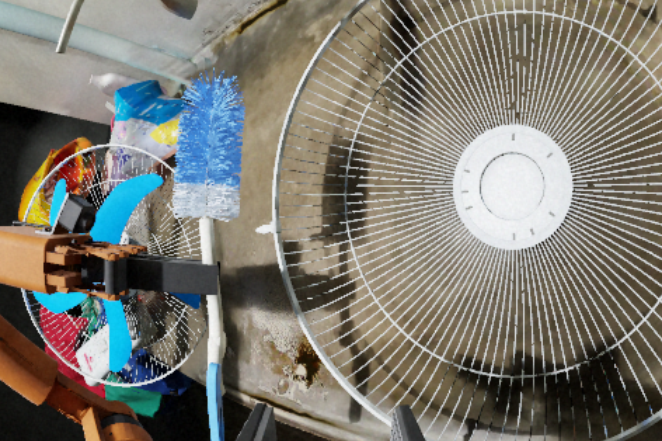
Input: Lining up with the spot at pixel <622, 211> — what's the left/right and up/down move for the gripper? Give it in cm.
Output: Right 23.1 centimeters, up 8.6 centimeters
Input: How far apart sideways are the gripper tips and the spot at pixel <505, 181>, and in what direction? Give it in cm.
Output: Right 14.4 centimeters
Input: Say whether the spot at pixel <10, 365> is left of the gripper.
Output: Yes
